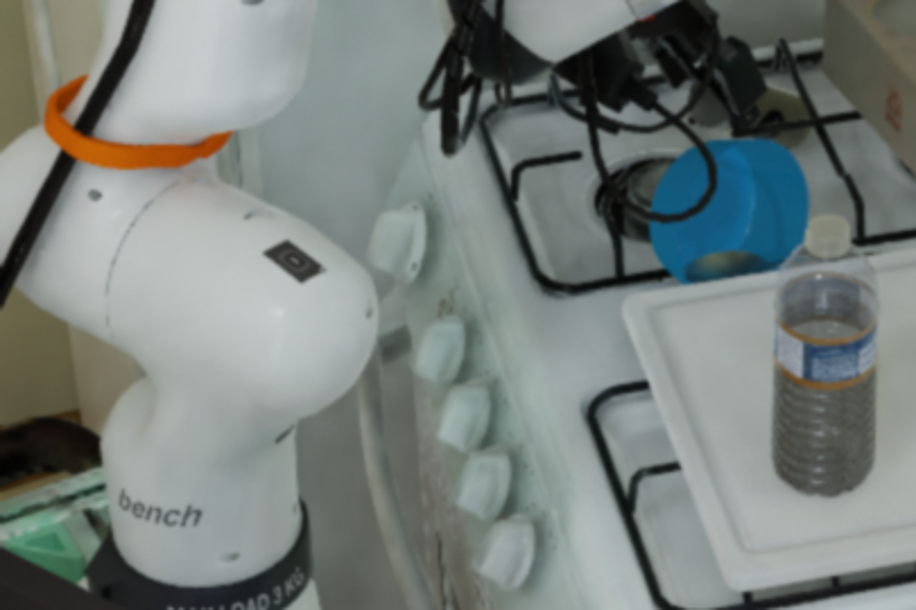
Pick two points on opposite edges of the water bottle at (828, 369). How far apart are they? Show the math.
Real span ~ 6.4 cm
Edges: (773, 368), (877, 370)
Span in pixels = sqrt((877 - 773)**2 + (370 - 368)**2) = 104 px
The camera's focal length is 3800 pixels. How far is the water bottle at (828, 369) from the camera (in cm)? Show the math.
Distance = focal length * real span / span in pixels = 3800 * 6.4 / 104 = 233.8 cm
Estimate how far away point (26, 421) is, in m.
2.567
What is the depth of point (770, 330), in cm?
251.5
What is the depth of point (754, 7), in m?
2.877
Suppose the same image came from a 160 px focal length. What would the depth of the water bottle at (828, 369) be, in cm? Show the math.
Distance = focal length * real span / span in pixels = 160 * 6.4 / 104 = 9.8 cm
